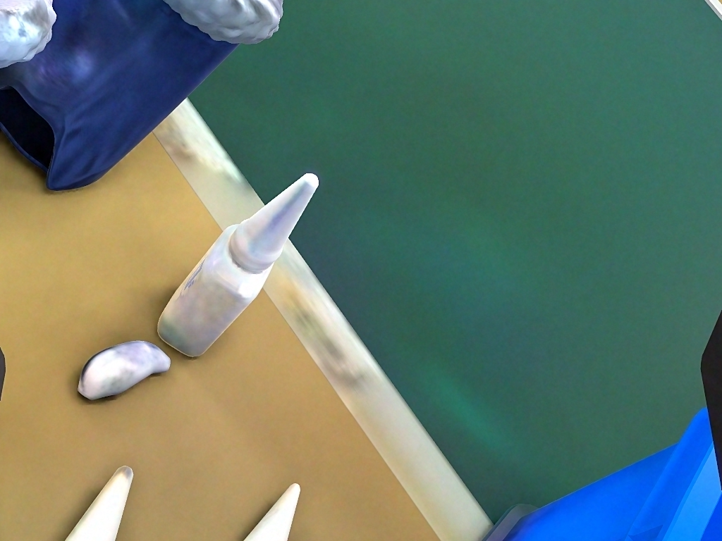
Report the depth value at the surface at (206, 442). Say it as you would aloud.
Four hundred forty-six millimetres.
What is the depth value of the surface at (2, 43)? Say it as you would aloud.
Three hundred twenty-two millimetres.
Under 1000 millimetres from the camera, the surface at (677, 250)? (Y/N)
Y.
